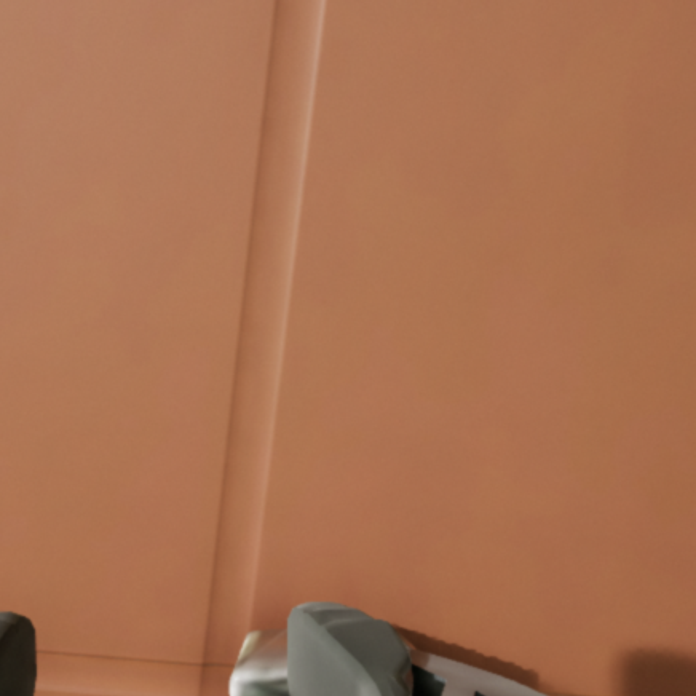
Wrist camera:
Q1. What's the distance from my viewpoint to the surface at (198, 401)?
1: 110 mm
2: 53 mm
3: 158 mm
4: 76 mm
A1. 3

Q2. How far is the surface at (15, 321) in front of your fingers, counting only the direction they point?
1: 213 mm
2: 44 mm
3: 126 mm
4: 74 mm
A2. 2

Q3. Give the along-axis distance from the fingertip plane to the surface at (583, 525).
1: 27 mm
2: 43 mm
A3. 2

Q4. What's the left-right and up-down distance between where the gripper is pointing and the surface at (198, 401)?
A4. 4 mm to the right and 17 mm up

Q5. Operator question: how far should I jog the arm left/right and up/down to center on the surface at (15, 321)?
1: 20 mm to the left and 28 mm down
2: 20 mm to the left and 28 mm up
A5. 2

